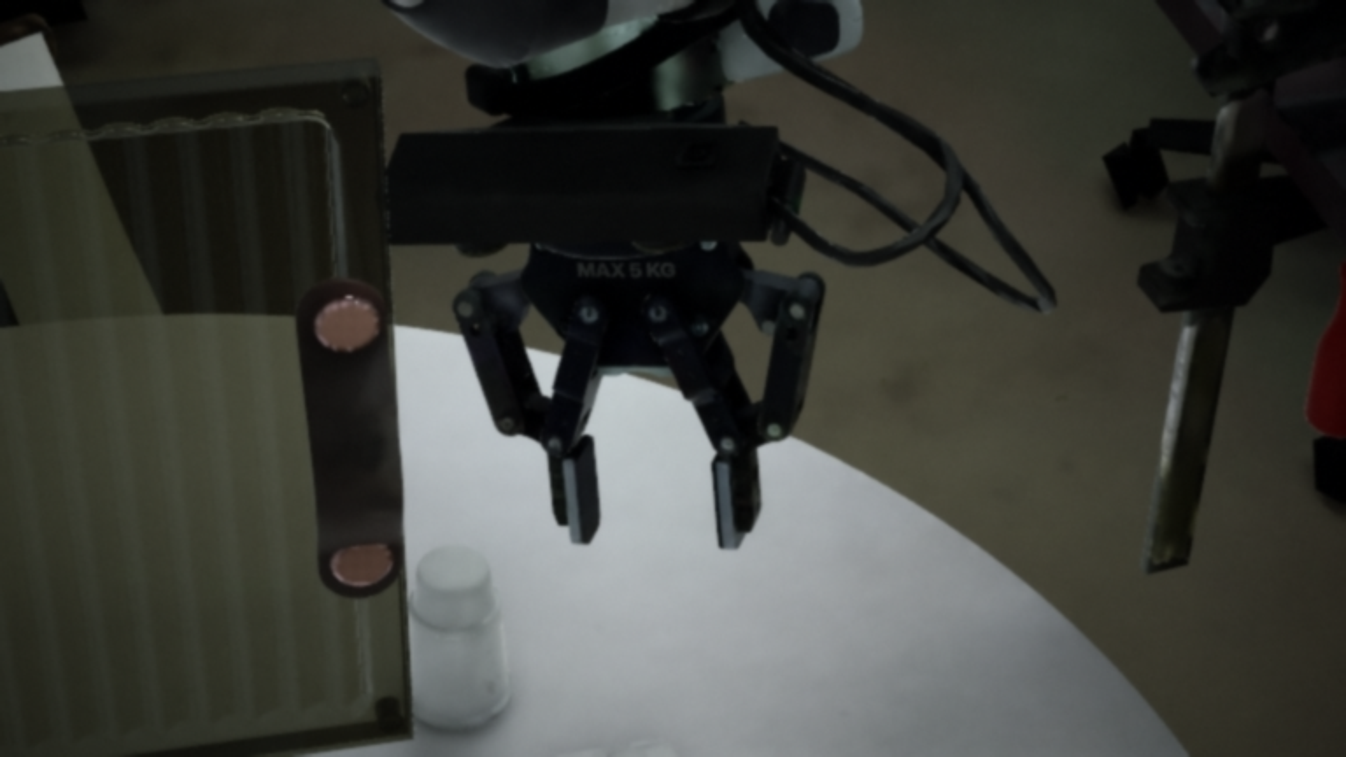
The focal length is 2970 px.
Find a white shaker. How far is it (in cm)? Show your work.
Location: (453, 656)
Endpoints: (455, 545), (464, 728)
Size in the image = sqrt((464 - 455)^2 + (728 - 545)^2) = 183 px
Physical size: about 7.8 cm
Distance from the camera = focal length * physical size / size in the image = 2970 * 7.8 / 183 = 126.6 cm
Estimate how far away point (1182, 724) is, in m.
2.241
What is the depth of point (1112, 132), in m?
2.866
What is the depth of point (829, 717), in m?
1.217
